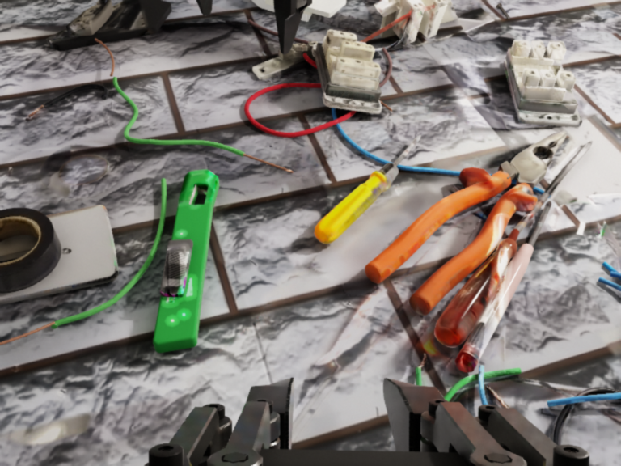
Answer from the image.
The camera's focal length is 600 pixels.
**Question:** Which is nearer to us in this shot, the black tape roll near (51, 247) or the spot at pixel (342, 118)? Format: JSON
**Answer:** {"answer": "black tape roll near (51, 247)"}

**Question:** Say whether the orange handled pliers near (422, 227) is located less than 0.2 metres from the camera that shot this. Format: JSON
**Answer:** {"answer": false}

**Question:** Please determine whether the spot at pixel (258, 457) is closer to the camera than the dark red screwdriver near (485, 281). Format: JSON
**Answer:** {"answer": true}

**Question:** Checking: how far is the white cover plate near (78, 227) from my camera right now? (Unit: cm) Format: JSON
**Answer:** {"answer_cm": 41.0}

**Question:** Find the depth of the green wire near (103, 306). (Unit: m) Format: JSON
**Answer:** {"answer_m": 0.369}

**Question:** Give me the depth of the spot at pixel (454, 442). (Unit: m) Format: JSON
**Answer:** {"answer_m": 0.139}

